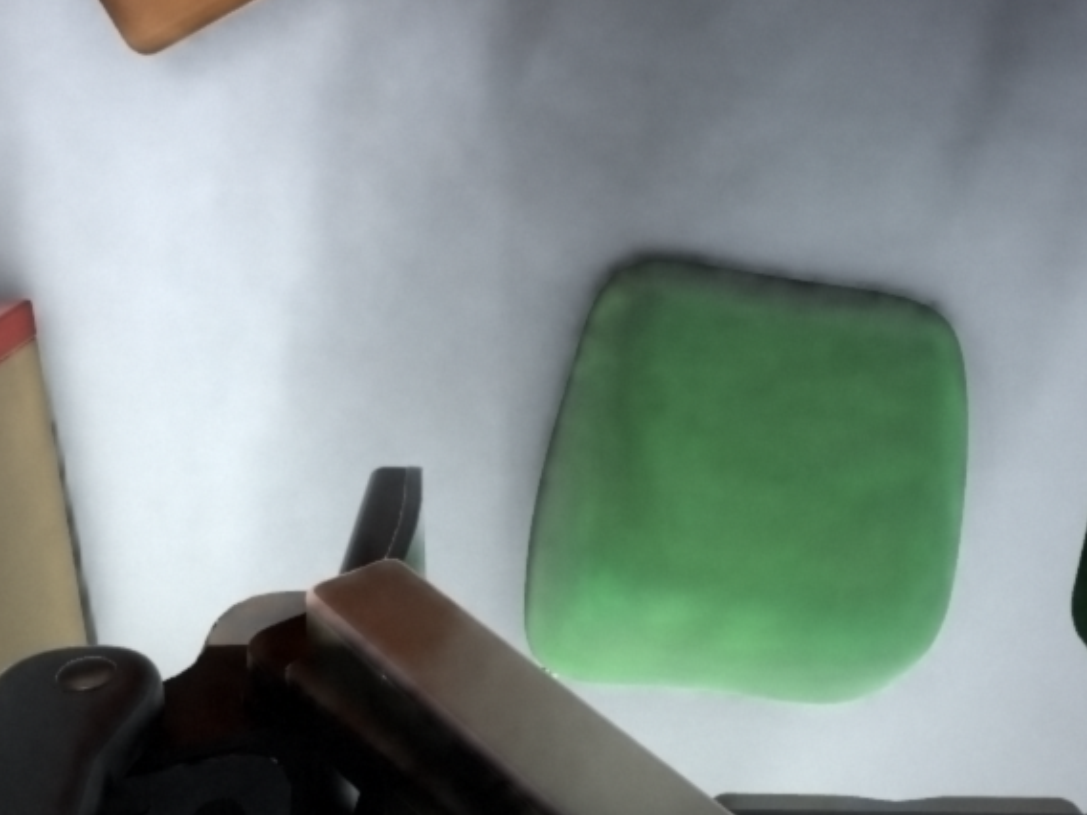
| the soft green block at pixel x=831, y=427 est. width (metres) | 0.083 |
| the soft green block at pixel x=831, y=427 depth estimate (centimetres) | 24.8 |
